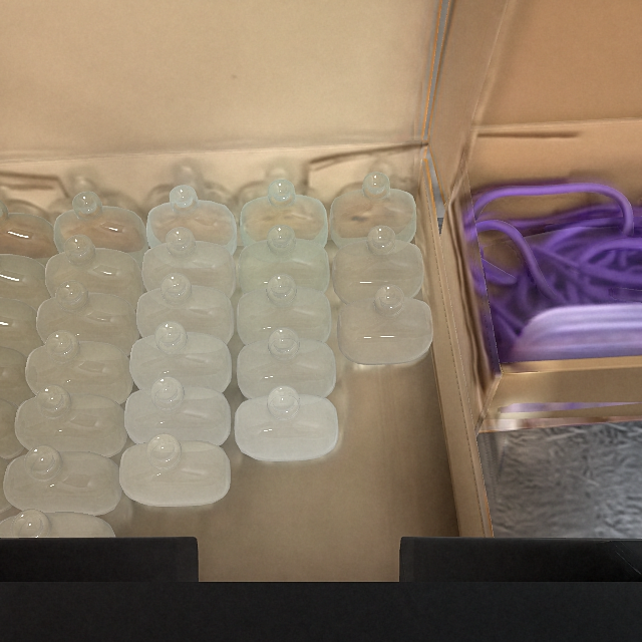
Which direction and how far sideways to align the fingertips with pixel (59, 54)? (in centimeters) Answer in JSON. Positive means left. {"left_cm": 8.5}
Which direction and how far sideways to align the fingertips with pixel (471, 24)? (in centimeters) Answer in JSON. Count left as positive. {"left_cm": -4.7}
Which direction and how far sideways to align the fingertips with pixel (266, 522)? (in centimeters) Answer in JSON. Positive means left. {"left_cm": 1.8}
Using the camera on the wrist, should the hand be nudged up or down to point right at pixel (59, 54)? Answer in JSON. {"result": "up"}
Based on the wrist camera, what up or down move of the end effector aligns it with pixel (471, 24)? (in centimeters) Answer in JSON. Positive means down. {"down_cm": -11.7}
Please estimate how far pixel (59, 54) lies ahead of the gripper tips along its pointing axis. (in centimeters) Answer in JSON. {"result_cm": 14.0}
